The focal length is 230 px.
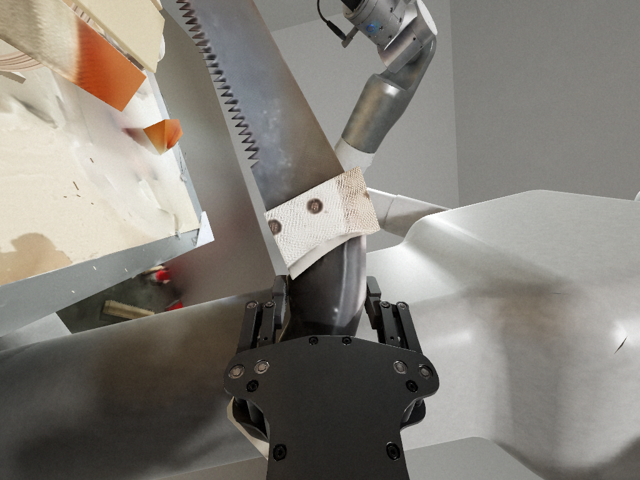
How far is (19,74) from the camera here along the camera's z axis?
0.251 m

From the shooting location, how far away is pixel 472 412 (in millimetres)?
188

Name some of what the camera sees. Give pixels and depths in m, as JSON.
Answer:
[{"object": "batten", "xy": [114, 307], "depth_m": 0.853}, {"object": "pruning saw", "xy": [334, 232], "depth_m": 0.147}]

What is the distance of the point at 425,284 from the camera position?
0.210 meters

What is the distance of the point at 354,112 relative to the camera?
0.454 meters

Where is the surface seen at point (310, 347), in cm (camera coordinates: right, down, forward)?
(-0.4, 5.0, 10.6)

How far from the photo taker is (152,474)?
0.670ft

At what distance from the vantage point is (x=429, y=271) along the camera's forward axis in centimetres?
22.7

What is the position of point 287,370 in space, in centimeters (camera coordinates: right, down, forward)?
(-1.4, 5.5, 9.6)

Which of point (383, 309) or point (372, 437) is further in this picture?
point (383, 309)

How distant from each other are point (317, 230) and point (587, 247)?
20.8 cm

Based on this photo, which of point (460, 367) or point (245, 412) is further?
point (460, 367)

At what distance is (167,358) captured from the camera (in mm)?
211

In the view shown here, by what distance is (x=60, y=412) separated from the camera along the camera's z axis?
0.201 m

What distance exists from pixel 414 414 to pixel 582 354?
0.382ft

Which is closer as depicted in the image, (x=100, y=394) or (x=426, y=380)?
(x=426, y=380)

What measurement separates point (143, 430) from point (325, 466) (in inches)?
8.47

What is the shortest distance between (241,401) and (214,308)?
169mm
